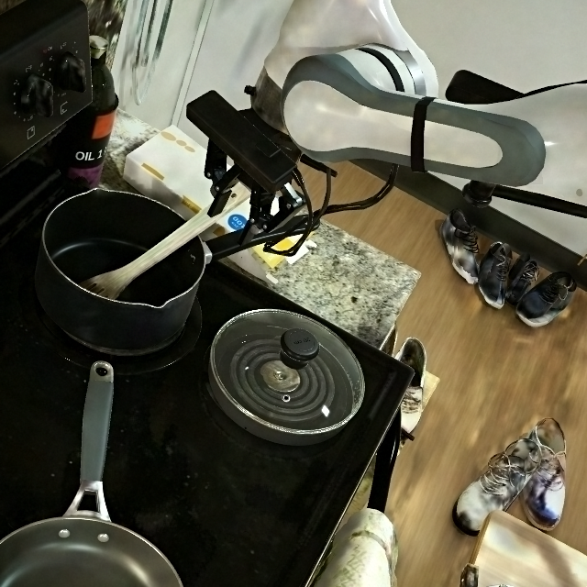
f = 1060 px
(1) Please report the distance between the lens and the sneaker seen at (484, 498).
Solution: approximately 249 centimetres
(2) distance from camera to the glass lid seen at (261, 353)?
Solution: approximately 134 centimetres
(3) Which sits closer to the camera, the surface at (238, 92) or the dark trainer seen at (535, 311), in this frame?
Solution: the surface at (238, 92)
(4) Depth reading at the surface at (109, 336)?
Solution: approximately 128 centimetres
(5) How far from the camera would you say the surface at (572, 424) is?
Solution: approximately 287 centimetres
(6) What depth would a depth sensor at the camera report for the surface at (140, 25)?
Solution: approximately 181 centimetres
(7) What distance is there between the glass lid seen at (261, 353) and the surface at (470, 354)?
Solution: approximately 169 centimetres
(8) What's the distance to the surface at (16, 245) from the camera position?
Solution: approximately 140 centimetres
